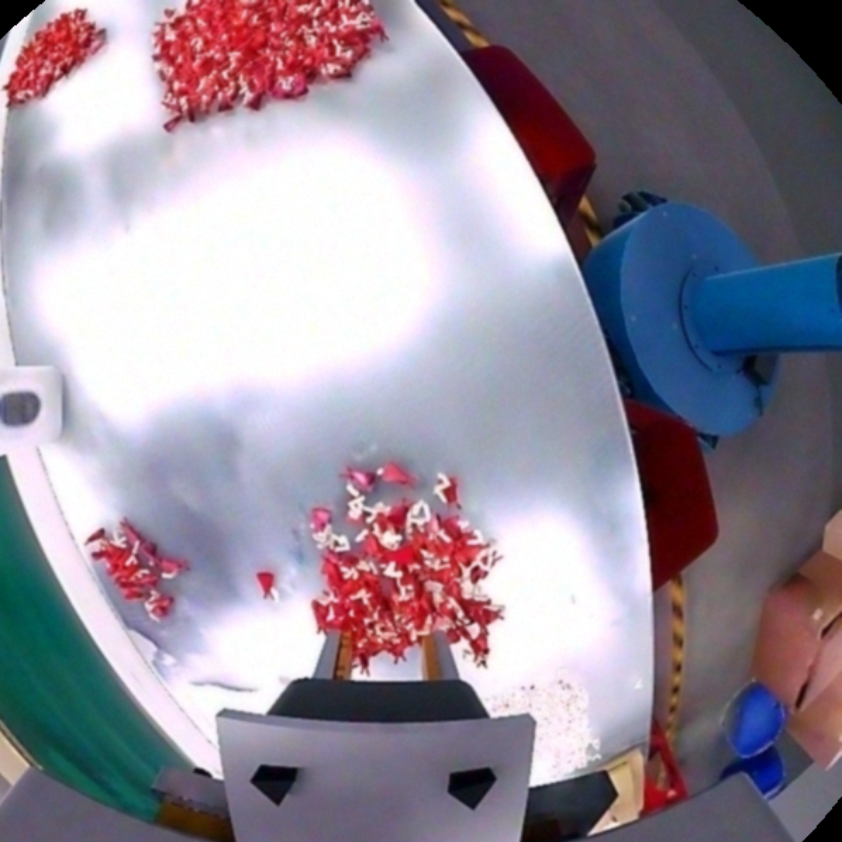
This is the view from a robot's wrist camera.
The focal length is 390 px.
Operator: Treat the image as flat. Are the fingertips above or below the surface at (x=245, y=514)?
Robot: below
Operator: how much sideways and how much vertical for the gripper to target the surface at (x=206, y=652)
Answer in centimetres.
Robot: left: 10.5, down: 6.5
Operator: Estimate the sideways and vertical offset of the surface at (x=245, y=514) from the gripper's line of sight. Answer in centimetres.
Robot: left: 6.6, up: 2.3
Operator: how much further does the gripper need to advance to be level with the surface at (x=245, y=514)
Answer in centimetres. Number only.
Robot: 6.2
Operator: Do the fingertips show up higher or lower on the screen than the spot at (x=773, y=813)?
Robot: higher
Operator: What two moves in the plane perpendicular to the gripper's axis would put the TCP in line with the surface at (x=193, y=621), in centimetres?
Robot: left: 10.7, down: 4.3
